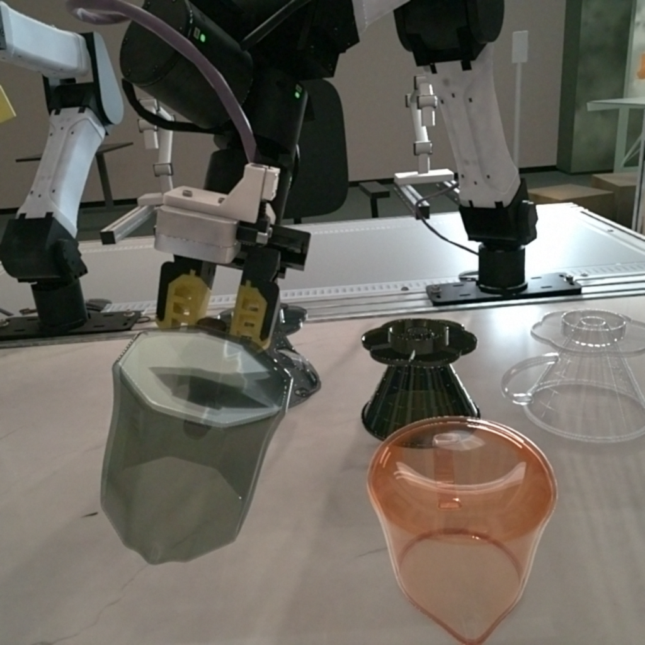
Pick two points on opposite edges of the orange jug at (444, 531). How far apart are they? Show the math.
Actual size ≈ 11.4 cm
Edges: (416, 607), (487, 420)
Apparent size = √((487 - 416)² + (607 - 420)²) = 200 px
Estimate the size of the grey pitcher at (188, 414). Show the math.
Actual size ≈ 14.6 cm
Edges: (137, 552), (224, 322)
Apparent size = √((224 - 137)² + (552 - 322)²) = 246 px
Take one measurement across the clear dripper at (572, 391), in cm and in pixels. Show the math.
Actual size ≈ 11.1 cm
Edges: (572, 310), (572, 439)
Apparent size = 439 - 310 = 129 px
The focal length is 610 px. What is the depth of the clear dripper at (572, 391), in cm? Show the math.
Depth = focal length · actual size / apparent size = 610 · 11.1 / 129 = 52.5 cm
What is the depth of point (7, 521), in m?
0.454
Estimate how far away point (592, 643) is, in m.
0.319
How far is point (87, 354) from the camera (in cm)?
75.1
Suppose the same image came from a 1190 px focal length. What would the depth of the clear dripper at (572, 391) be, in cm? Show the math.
Depth = focal length · actual size / apparent size = 1190 · 11.1 / 129 = 102.4 cm
